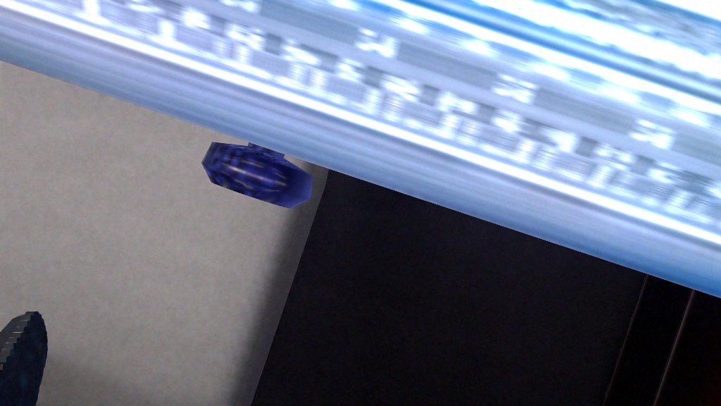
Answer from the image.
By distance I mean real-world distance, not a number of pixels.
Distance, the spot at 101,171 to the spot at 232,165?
The distance separating the spot at 101,171 and the spot at 232,165 is roughly 0.438 m.
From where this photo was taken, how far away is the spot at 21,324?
The spot at 21,324 is at a depth of 0.100 m.
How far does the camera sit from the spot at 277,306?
The spot at 277,306 is at a depth of 0.701 m.
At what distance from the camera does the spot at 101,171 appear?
The depth at the spot at 101,171 is 0.610 m.
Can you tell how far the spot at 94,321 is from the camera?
The spot at 94,321 lies at roughly 0.610 m from the camera.
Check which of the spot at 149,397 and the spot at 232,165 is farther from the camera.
Between the spot at 232,165 and the spot at 149,397, the one that lies farther from the camera is the spot at 149,397.
